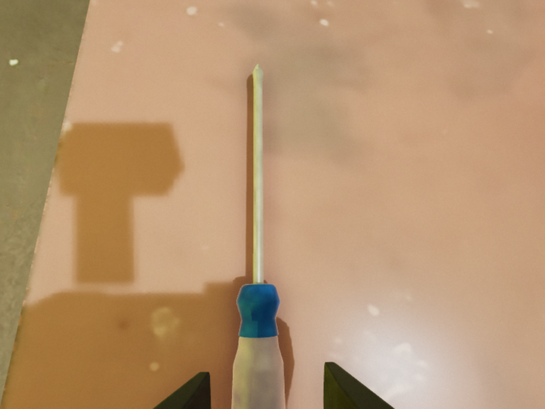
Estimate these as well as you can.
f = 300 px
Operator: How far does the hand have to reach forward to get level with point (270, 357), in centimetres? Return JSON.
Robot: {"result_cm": 1.1}
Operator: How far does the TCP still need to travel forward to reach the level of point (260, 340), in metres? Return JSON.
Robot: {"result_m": 0.013}
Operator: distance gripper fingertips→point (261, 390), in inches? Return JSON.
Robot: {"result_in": 0.3}
